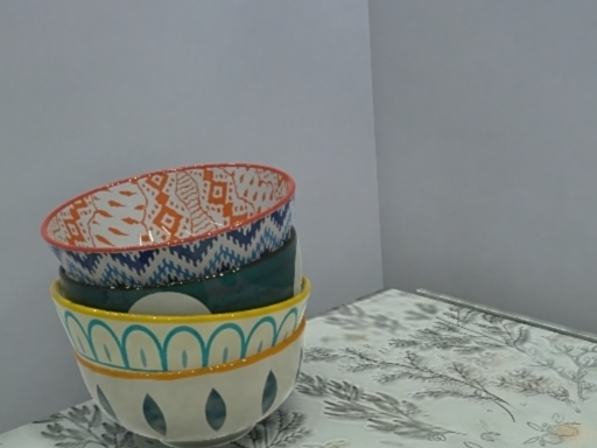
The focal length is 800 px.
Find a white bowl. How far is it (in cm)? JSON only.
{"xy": [252, 386], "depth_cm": 36.9}
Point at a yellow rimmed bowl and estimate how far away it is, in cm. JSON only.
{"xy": [195, 348], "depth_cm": 34.7}
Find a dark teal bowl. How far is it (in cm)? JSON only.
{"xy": [236, 287], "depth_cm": 34.7}
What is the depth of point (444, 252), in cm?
62.7
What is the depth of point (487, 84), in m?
0.551
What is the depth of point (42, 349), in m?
0.489
